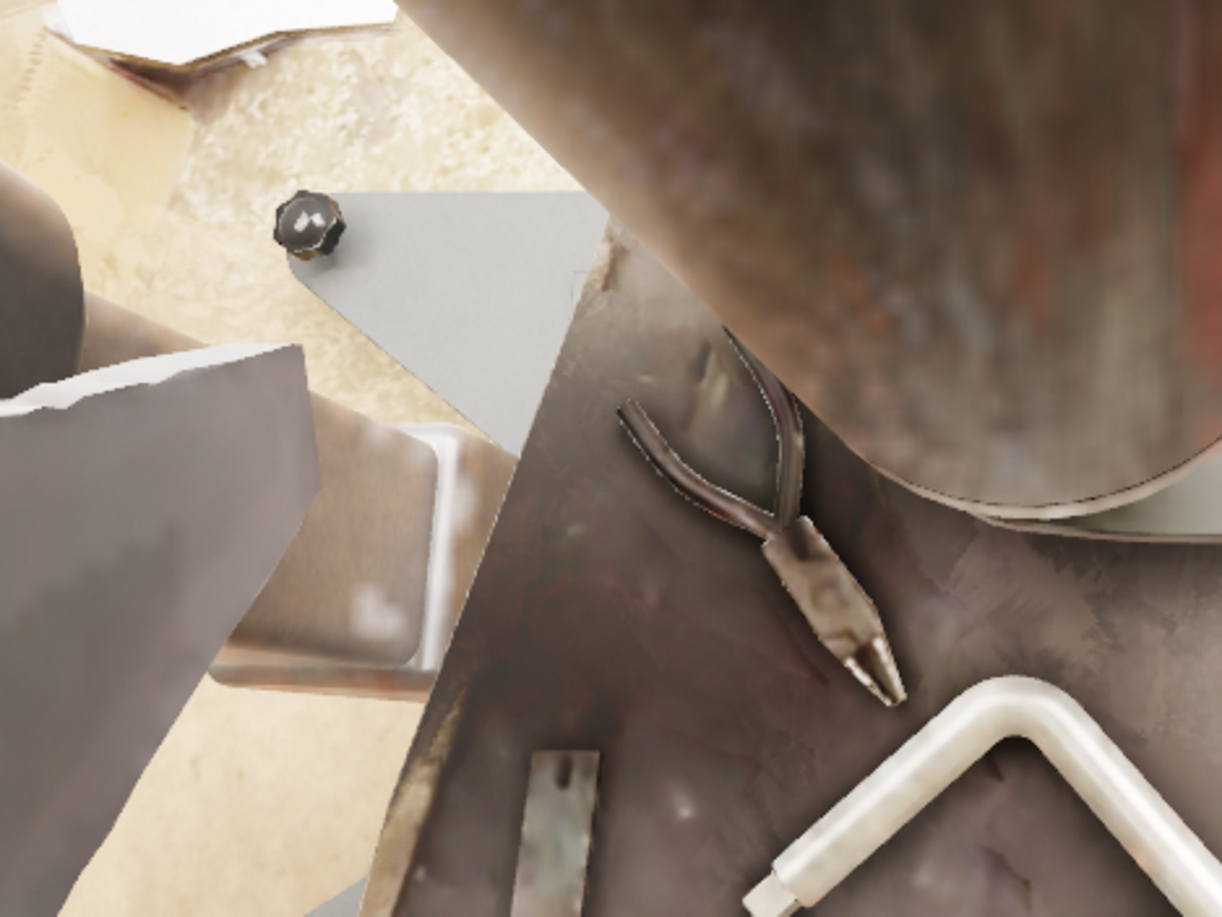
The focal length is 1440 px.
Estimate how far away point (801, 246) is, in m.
0.163
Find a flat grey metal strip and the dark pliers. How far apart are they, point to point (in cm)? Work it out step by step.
Flat grey metal strip: at (564, 819), depth ~ 45.0 cm
Dark pliers: at (837, 626), depth ~ 43.9 cm
Gap in the image plane ~ 10.6 cm
Depth gap = 45.0 - 43.9 = 1.1 cm
Total distance = sqrt(gap in the image plane**2 + depth gap**2) = sqrt(10.6**2 + 1.1**2) = 10.7 cm
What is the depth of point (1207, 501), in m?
0.399
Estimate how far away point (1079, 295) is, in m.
0.184
